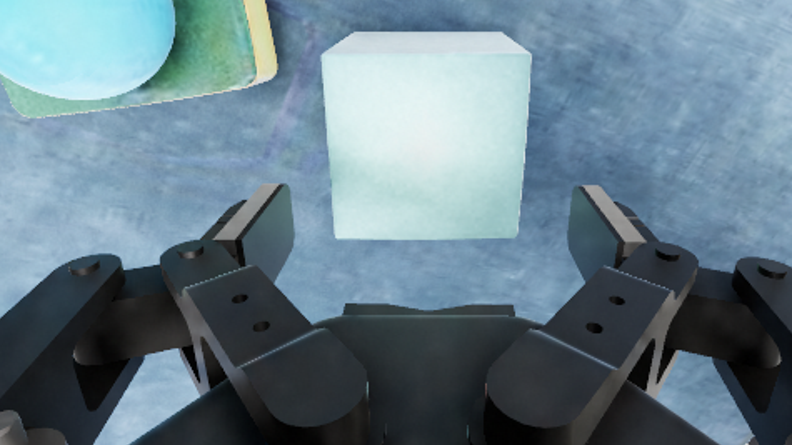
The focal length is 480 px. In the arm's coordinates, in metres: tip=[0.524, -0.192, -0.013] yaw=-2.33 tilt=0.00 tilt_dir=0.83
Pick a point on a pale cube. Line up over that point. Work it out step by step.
Pale cube: pixel (422, 105)
Where the gripper would land: (432, 176)
Offset right in the image ≈ -0.003 m
Offset up in the image ≈ 0.026 m
Image right, in the arm's axes = (cos(yaw), sin(yaw)) = (cos(-2.33), sin(-2.33)) = (-0.688, -0.725)
Image up, in the arm's axes = (-sin(yaw), cos(yaw)) = (0.725, -0.688)
Move = offset right × image right + offset up × image up = -0.003 × (-0.688, -0.725) + 0.026 × (0.725, -0.688) = (0.021, -0.016) m
Target = tip + move = (0.524, -0.192) + (0.021, -0.016) = (0.545, -0.208) m
Distance to move = √(0.021² + (-0.016)²) = 0.026 m
Lined up before the move (within 0.02 m)? 0.026 ≥ 0.02, so no
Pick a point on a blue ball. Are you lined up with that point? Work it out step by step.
Blue ball: pixel (54, 14)
Where the gripper would land: (432, 176)
Offset right in the image ≈ -0.111 m
Offset up in the image ≈ 0.056 m
Image right, in the arm's axes = (cos(yaw), sin(yaw)) = (cos(-2.33), sin(-2.33)) = (-0.688, -0.725)
Image up, in the arm's axes = (-sin(yaw), cos(yaw)) = (0.725, -0.688)
Move = offset right × image right + offset up × image up = -0.111 × (-0.688, -0.725) + 0.056 × (0.725, -0.688) = (0.117, 0.042) m
Target = tip + move = (0.524, -0.192) + (0.117, 0.042) = (0.641, -0.150) m
Distance to move = √(0.117² + 0.042²) = 0.124 m
Lined up (within 0.02 m)? 0.124 ≥ 0.02, so no
